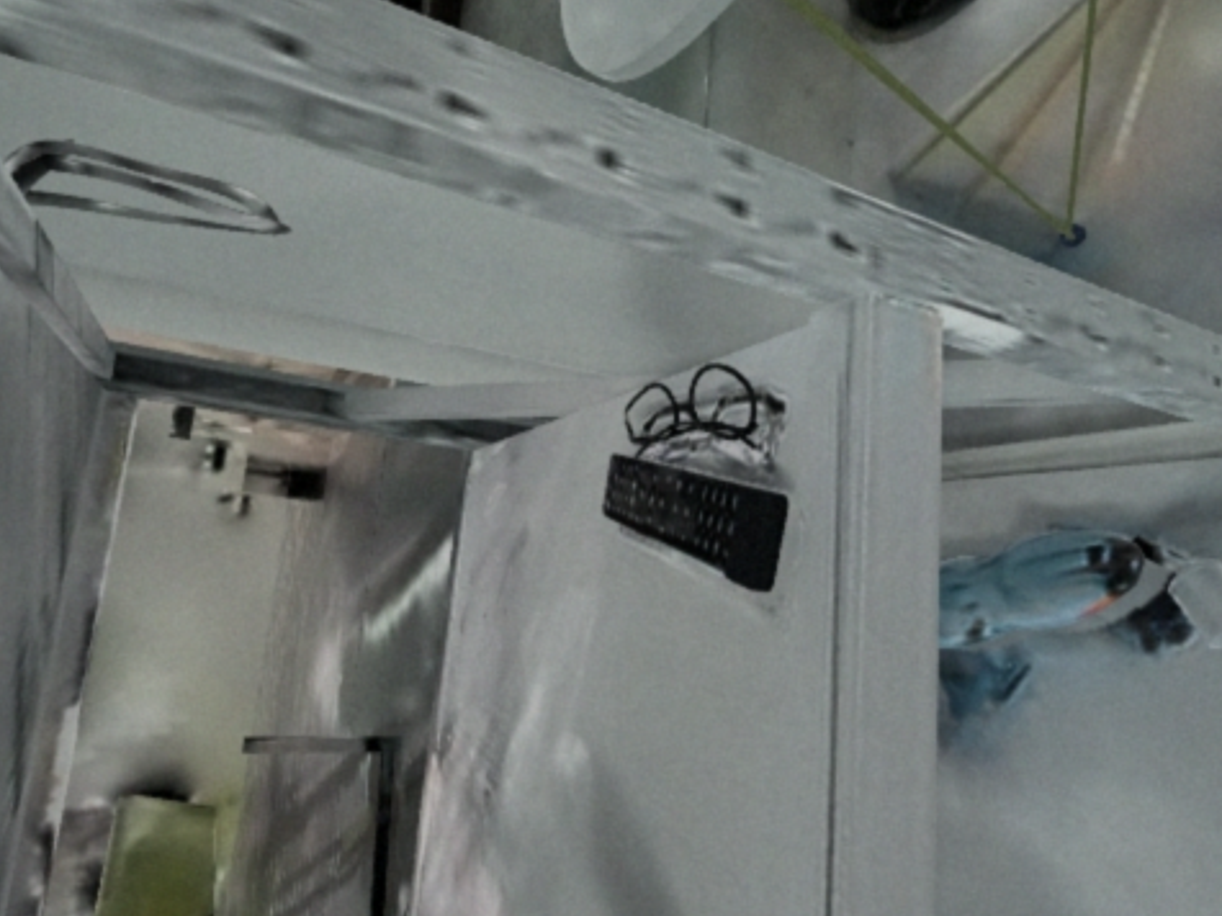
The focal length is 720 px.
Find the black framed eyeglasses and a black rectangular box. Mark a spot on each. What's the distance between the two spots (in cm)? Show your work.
Black framed eyeglasses: pixel (639, 441), depth ~ 46.9 cm
Black rectangular box: pixel (672, 503), depth ~ 41.6 cm
Difference in the image plane ~ 3.9 cm
Depth difference = 46.9 - 41.6 = 5.3 cm
Straight-line distance = sqrt(difference in the image plane**2 + depth difference**2) = sqrt(3.9**2 + 5.3**2) = 6.6 cm
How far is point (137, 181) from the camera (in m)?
0.44
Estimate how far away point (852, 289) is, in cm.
33.4
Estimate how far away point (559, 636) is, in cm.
57.2
